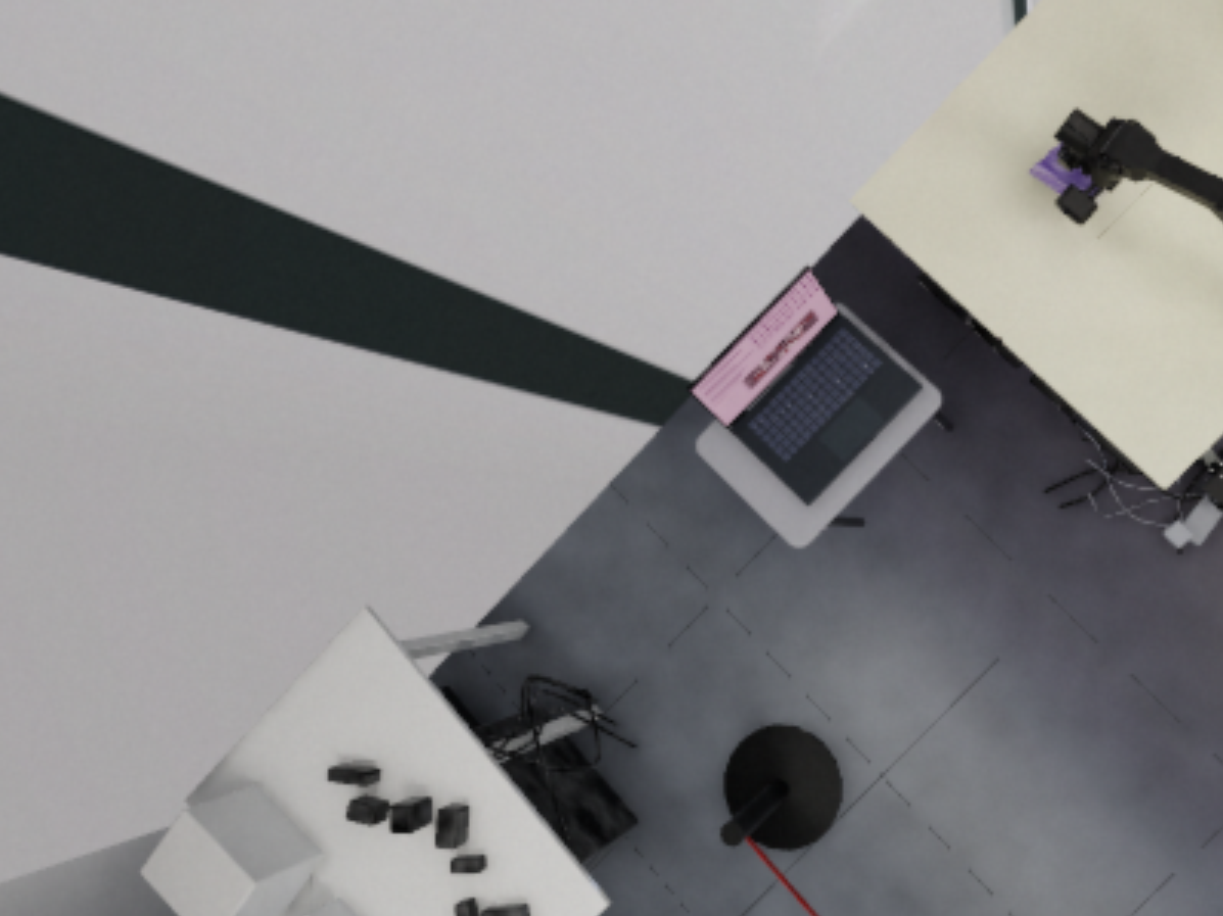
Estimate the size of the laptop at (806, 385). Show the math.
True size ≈ 33.3 cm
Edges: (747, 328), (867, 444)
Apparent size = √((867 − 747)² + (444 − 328)²) = 167 px
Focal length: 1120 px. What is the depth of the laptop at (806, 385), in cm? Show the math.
Distance from the camera = focal length × true size / apparent size = 1120 × 33.3 / 167 = 223.3 cm
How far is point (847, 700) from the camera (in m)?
2.789
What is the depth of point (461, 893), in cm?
226.5
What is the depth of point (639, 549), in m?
2.973
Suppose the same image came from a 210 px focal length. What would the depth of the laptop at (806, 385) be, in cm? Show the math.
Distance from the camera = focal length × true size / apparent size = 210 × 33.3 / 167 = 41.9 cm
